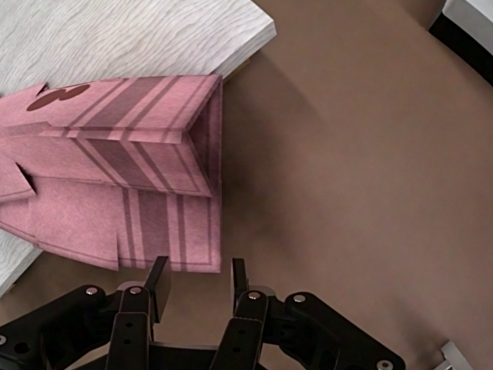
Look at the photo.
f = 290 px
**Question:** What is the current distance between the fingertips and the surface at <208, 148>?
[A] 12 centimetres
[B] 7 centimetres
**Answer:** [B]

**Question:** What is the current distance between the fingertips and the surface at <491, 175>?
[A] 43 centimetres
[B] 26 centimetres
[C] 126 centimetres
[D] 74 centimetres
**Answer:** [B]

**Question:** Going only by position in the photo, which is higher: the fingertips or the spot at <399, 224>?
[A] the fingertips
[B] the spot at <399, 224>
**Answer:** [B]

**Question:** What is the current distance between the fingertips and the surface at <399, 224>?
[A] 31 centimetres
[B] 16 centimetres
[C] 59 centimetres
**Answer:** [B]

